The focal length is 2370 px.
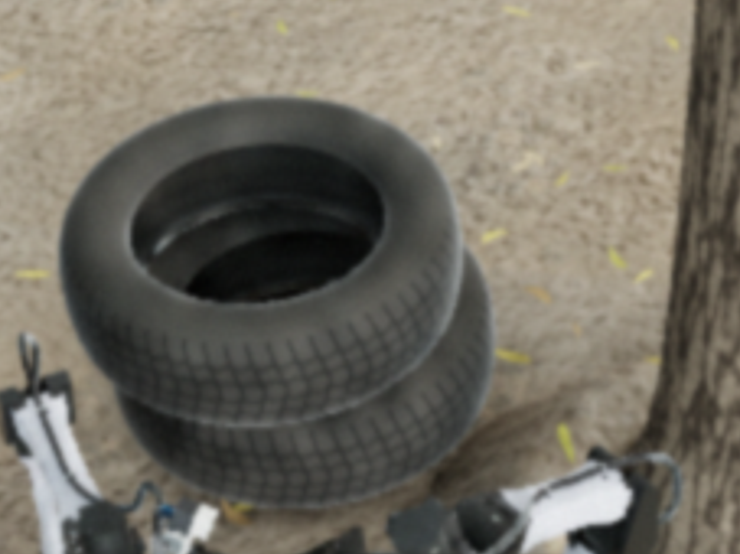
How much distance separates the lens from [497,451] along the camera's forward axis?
3488 millimetres

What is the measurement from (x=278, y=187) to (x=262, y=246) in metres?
0.16

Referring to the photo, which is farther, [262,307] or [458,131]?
[458,131]

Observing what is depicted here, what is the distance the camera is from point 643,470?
3.28 meters

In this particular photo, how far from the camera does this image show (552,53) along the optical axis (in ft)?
14.15

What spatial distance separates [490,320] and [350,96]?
0.83 meters

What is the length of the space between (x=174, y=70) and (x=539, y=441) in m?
1.26

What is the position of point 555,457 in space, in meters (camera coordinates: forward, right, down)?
(3.396, 0.266, 0.259)

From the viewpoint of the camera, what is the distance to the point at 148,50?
4.39m

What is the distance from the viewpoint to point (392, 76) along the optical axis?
429.4 centimetres

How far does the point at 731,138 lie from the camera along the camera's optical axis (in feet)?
9.34

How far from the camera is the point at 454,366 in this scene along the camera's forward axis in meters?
3.46

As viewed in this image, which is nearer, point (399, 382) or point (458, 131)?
point (399, 382)

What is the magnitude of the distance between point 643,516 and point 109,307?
2.996 ft

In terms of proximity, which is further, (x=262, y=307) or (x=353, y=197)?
(x=353, y=197)

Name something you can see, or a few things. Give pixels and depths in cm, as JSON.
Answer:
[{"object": "stacked tyres", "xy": [207, 213], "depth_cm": 367.8}]

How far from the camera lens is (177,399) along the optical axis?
332.9 centimetres

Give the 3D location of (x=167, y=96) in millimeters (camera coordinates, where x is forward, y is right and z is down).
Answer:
(4293, -367, -329)
